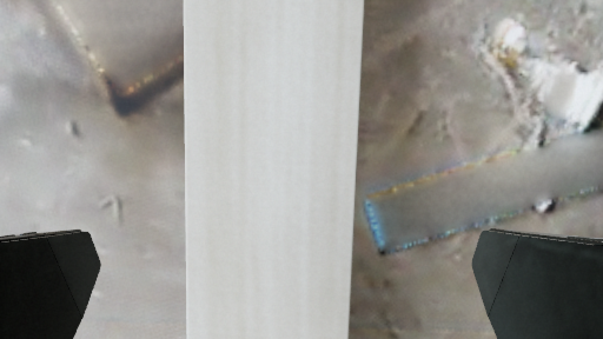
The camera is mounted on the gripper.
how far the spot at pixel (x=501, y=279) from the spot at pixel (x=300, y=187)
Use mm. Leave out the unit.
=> 88
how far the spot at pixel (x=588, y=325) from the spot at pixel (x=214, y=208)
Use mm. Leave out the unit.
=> 129
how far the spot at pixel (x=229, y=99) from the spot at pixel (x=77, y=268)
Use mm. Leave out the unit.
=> 83
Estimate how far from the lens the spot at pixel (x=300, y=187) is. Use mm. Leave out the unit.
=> 180
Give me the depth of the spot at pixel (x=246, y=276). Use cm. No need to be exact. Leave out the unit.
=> 19
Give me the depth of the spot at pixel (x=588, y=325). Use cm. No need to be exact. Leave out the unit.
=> 7
